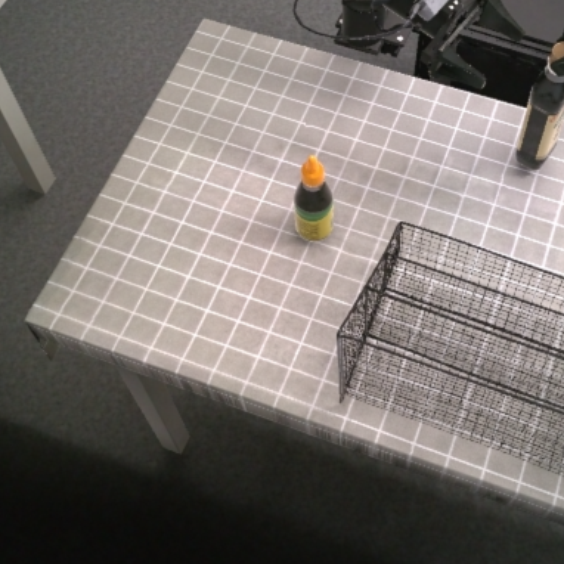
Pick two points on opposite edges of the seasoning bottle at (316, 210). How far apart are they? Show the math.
Physical size ≈ 5.6 cm
Edge pixels: (293, 210), (333, 210)
Size in pixels = 333 − 293 = 40 px
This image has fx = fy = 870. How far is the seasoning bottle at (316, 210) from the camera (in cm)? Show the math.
Distance = focal length × physical size / size in pixels = 870 × 5.6 / 40 = 121.8 cm
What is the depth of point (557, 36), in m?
1.514
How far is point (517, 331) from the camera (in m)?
1.216
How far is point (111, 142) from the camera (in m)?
2.257
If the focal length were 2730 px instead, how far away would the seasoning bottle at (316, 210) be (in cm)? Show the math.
Distance = focal length × physical size / size in pixels = 2730 × 5.6 / 40 = 382.2 cm
